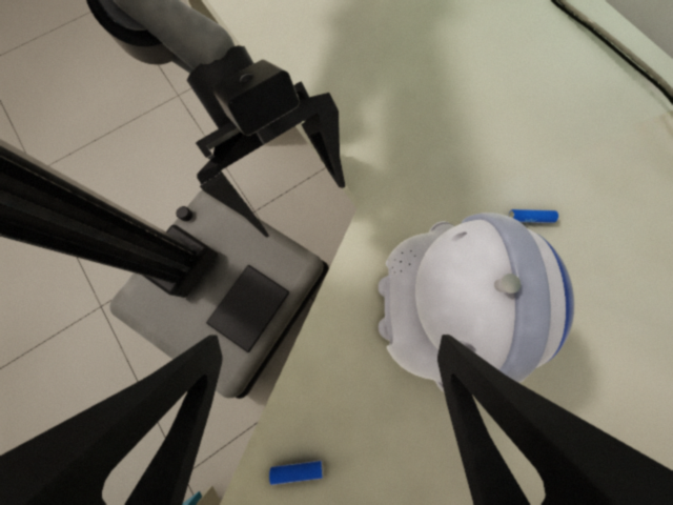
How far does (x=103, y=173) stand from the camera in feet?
3.920

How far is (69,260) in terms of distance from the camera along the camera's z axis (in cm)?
111.3

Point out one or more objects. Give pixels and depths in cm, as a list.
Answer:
- black cable [633, 65]: 38.9 cm
- rounded plastic gadget [518, 273]: 15.7 cm
- blue battery [308, 473]: 28.6 cm

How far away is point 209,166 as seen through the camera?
294mm

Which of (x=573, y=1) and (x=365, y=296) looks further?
(x=573, y=1)

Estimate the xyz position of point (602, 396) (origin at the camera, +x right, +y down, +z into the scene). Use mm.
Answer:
(269, 145, 313)

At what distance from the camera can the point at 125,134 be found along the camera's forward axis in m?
1.235

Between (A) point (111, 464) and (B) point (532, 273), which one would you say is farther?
(B) point (532, 273)

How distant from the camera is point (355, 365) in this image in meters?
0.322

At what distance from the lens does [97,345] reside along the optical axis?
1041 millimetres

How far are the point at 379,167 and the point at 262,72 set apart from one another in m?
0.210

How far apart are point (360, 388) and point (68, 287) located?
1239 mm

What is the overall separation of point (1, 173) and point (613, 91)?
2.456 ft

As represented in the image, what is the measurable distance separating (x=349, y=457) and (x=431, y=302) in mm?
213

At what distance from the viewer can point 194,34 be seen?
0.223m

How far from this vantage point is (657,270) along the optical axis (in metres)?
0.343

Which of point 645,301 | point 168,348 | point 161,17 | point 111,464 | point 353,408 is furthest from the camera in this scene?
point 168,348

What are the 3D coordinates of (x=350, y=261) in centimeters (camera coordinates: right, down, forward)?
(1.6, 1.0, 34.8)
